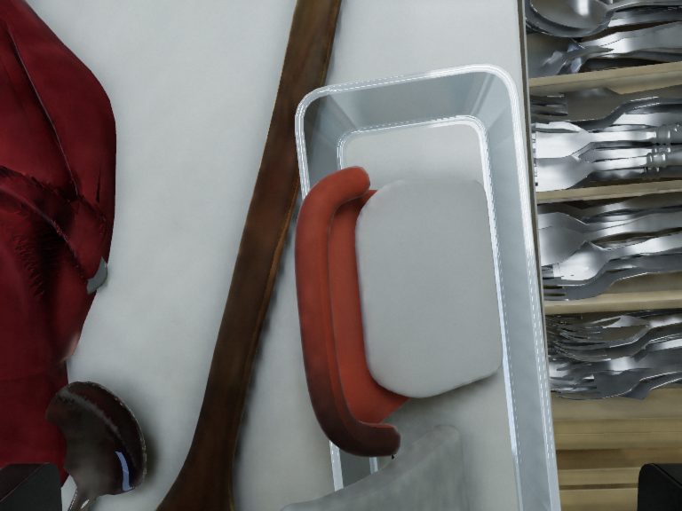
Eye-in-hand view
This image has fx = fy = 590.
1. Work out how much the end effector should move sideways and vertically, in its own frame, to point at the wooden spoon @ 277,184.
To line the gripper up with the wooden spoon @ 277,184 in its own frame, it should move 23 millimetres to the left and 56 millimetres up.
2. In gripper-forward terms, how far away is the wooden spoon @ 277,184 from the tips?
That'd be 108 millimetres.
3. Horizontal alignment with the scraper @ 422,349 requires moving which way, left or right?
Looks like right.
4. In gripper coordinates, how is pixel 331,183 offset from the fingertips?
Estimate: 4 millimetres to the left, 54 millimetres up and 62 millimetres forward.
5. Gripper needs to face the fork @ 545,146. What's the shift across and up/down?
You'd go 125 millimetres to the right and 86 millimetres up.
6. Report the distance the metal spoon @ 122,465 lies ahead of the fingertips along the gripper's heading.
Looks like 124 millimetres.
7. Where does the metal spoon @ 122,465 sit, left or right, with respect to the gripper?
Should be left.
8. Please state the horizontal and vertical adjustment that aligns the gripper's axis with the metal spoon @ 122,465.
The alignment correction needed for the metal spoon @ 122,465 in the end effector's frame is 86 millimetres to the left and 52 millimetres down.
